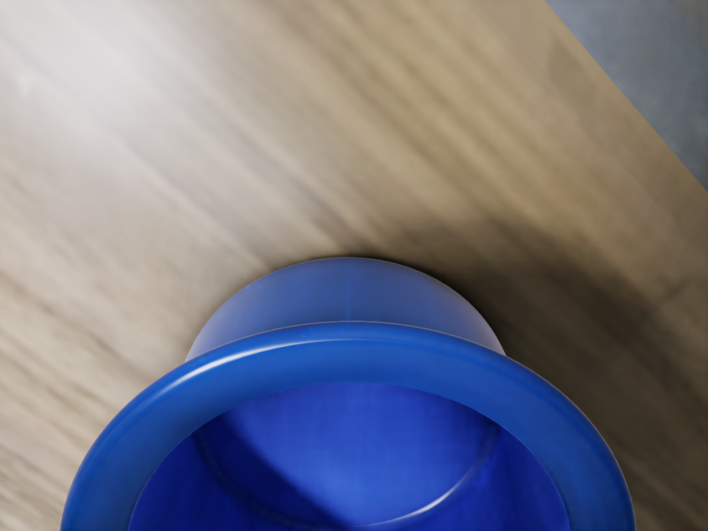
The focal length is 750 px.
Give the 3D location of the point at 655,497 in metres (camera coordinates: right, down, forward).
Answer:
(0.064, 0.049, 0.161)

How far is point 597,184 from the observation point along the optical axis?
0.437ft

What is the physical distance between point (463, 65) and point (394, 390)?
0.062 m

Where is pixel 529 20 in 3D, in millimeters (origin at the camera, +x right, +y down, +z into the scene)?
(28, -40, 122)

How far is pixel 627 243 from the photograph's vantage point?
0.138m

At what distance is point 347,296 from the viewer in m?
0.118

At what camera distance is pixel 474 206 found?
13.4 centimetres

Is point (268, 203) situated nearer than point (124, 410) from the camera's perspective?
No

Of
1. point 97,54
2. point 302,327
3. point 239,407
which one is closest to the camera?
point 302,327

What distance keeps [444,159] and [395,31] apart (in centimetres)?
2.3

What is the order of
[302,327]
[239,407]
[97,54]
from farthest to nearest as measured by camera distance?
[239,407] > [97,54] > [302,327]

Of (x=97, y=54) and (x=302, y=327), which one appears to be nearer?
(x=302, y=327)

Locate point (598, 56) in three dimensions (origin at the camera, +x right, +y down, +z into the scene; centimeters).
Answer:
(4.0, -3.4, 12.4)

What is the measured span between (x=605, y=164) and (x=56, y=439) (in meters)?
0.118

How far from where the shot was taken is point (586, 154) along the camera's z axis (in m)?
0.131

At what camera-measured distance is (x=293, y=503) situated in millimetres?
157

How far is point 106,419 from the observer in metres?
0.150

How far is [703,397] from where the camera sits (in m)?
0.151

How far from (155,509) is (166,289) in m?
0.039

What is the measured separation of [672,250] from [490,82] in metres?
0.047

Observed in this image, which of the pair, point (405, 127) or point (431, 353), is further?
point (405, 127)

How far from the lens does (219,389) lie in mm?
95

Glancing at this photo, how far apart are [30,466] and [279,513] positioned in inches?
2.03
